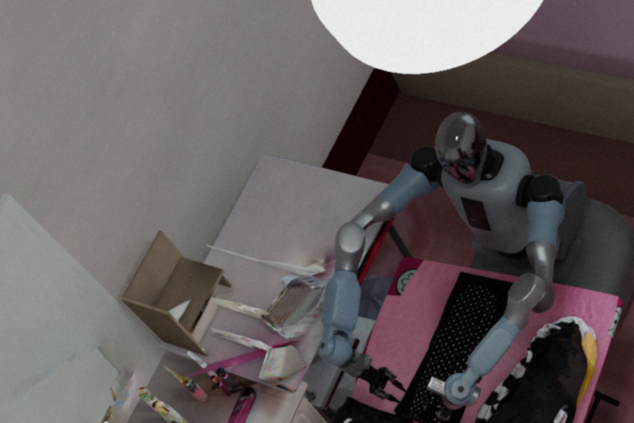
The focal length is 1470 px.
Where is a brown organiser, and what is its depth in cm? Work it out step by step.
Location: (152, 291)
Opposite edges: (158, 337), (200, 262)
Apparent size = sqrt((200 - 158)^2 + (337 - 262)^2) = 86 px
Physical size: about 28.6 cm
Distance = focal length * physical size / apparent size = 1470 * 28.6 / 86 = 488.9 cm
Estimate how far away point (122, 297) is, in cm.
468.6
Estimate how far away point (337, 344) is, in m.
4.49
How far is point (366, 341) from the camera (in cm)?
511.5
